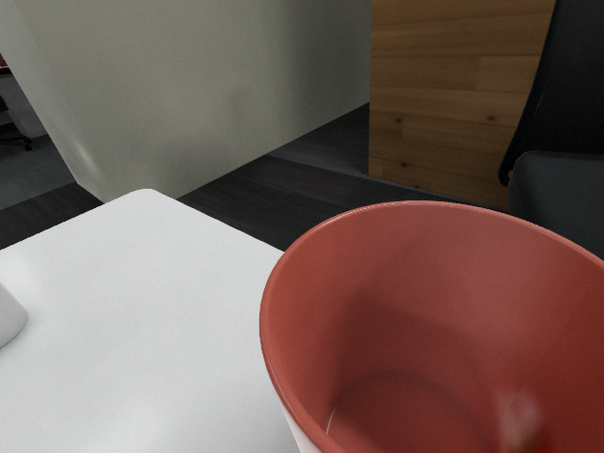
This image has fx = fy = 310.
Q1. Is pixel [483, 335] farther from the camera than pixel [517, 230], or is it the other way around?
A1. Checking pixel [483, 335] against pixel [517, 230], the farther from the camera turns out to be pixel [483, 335].

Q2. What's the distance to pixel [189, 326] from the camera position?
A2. Seen from the camera, pixel [189, 326] lies at a depth of 7.5 inches.

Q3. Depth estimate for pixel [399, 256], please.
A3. The distance between the lens and pixel [399, 256] is 4.4 inches.

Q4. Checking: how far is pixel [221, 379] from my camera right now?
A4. From the lens, pixel [221, 379] is about 6.3 inches away.

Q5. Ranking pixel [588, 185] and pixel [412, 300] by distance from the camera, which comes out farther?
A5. Of the two, pixel [588, 185] and pixel [412, 300], the farther is pixel [588, 185].

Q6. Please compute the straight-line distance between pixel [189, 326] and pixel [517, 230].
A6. The Euclidean distance from pixel [189, 326] to pixel [517, 230] measures 7.0 inches.

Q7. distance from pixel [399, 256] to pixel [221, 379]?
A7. Straight-line distance, pixel [399, 256] to pixel [221, 379]: 4.5 inches.

